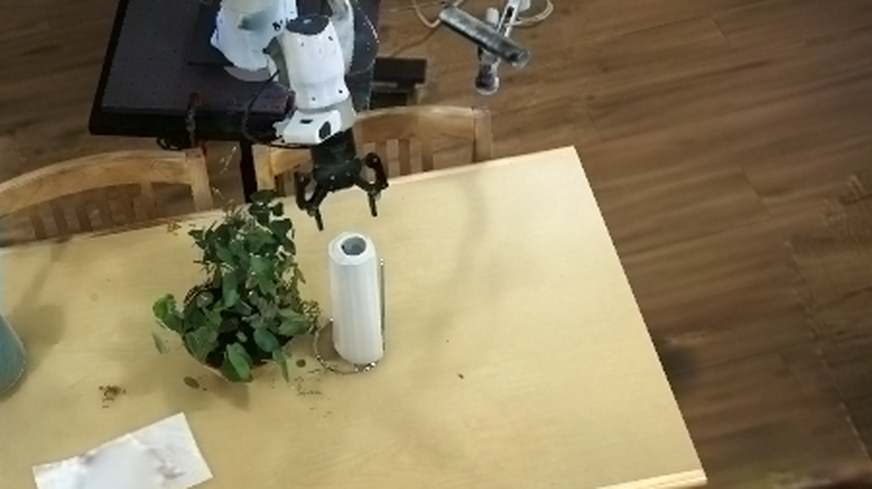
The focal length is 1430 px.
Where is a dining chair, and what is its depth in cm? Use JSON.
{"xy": [165, 163], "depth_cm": 276.4}
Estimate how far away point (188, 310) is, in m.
2.53
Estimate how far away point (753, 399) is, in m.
3.27
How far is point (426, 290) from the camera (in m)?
2.64
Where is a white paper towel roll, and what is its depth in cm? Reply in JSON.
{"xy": [362, 325], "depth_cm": 246.1}
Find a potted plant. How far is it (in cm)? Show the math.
Position in the image: (256, 325)
Edge pixels: (208, 229), (261, 376)
Size in the image = √((261 - 208)² + (376 - 229)²) = 156 px
Physical size ≈ 27.3 cm
Distance = focal length × physical size / size in the image = 1430 × 27.3 / 156 = 250.2 cm
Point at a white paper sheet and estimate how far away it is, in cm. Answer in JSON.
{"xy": [86, 488], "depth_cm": 244.9}
